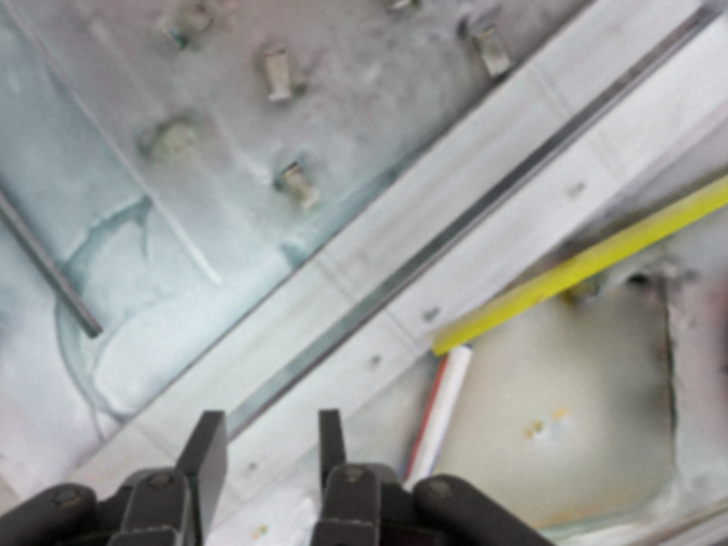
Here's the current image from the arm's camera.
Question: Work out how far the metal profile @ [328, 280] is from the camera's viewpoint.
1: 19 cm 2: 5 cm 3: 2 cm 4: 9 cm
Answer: 1

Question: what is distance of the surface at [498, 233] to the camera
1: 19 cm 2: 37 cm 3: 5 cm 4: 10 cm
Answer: 1

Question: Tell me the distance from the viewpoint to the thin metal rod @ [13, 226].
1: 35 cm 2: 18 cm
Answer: 2

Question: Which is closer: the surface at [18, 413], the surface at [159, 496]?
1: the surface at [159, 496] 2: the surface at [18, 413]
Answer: 1

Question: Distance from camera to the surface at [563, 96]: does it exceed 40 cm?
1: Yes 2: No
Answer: 2

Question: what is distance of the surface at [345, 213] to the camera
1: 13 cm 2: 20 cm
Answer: 2

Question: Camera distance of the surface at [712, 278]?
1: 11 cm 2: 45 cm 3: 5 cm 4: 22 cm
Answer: 4

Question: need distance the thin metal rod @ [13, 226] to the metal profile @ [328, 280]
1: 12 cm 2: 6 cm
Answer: 1

